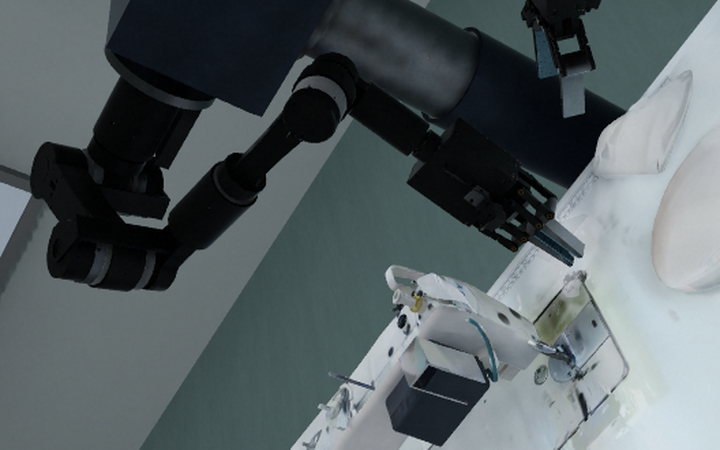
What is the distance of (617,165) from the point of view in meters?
1.226

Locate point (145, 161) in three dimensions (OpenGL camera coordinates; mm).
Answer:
(-311, 92, -1477)

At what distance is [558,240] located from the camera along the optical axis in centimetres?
118.1

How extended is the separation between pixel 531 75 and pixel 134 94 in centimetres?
57.2

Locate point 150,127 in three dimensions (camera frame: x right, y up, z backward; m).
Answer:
(-0.294, 0.137, -1.432)

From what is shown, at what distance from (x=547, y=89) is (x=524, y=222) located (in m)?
0.362

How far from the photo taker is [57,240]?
1264 millimetres

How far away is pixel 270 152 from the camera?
45.73 inches

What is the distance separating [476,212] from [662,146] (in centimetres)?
23.7

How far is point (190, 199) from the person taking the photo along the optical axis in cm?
123.3

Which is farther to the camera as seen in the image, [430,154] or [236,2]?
[236,2]

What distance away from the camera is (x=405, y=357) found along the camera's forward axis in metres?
1.084

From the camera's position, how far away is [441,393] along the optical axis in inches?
42.69

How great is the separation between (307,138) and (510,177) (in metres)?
0.236

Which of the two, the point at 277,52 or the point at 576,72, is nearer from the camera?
the point at 576,72

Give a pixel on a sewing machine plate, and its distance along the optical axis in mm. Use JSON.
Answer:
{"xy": [589, 327], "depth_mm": 1194}

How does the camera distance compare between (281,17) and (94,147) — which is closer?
(281,17)

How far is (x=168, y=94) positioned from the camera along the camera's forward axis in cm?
136.6
